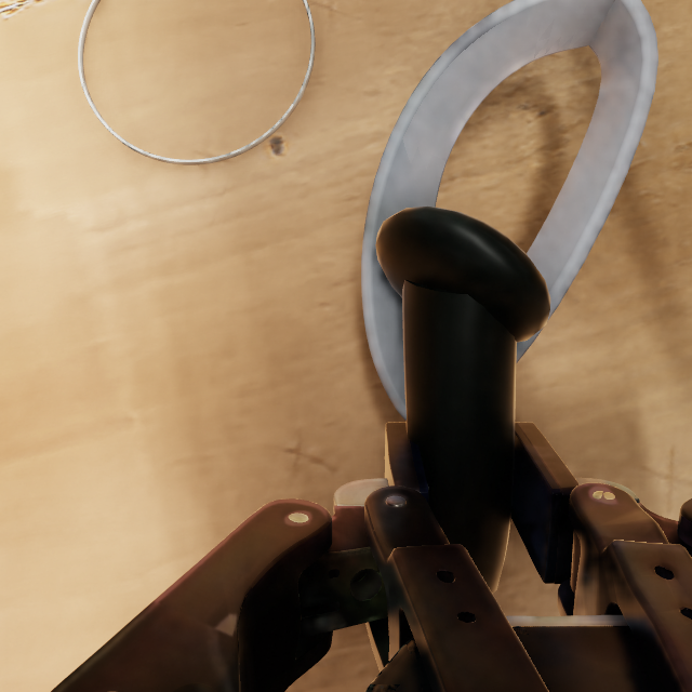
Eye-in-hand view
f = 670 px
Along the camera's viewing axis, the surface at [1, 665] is 0.209 m out.
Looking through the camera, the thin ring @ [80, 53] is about 0.224 m away.
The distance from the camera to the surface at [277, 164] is 0.219 m.
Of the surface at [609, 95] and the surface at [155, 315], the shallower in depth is the surface at [609, 95].
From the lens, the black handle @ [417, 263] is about 0.141 m away.
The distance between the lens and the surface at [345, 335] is 0.211 m.
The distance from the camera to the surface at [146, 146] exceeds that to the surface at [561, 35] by 0.060 m.
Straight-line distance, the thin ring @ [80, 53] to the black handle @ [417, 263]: 0.156 m.
